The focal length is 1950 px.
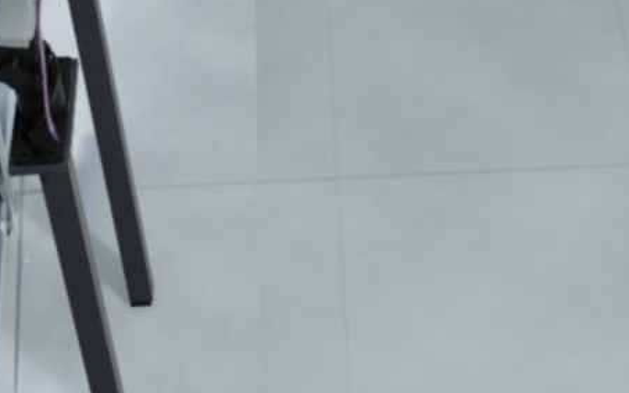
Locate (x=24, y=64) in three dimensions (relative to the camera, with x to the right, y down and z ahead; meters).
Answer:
(-0.373, -0.169, 2.481)

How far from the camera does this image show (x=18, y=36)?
8.037ft

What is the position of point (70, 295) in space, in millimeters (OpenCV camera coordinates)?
(-355, 144, 2822)

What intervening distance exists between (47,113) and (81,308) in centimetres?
46.7

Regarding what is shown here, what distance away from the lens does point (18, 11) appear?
2429 mm

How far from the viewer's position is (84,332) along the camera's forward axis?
9.458 ft

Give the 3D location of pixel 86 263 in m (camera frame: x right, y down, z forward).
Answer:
(-0.325, 0.095, 2.774)

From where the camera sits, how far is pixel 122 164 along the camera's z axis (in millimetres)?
3280

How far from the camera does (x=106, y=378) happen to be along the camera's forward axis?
9.713 ft

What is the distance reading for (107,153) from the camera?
3260 millimetres

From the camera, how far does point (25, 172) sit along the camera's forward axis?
8.275 feet

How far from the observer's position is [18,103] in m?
2.554

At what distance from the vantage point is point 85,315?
2856 millimetres
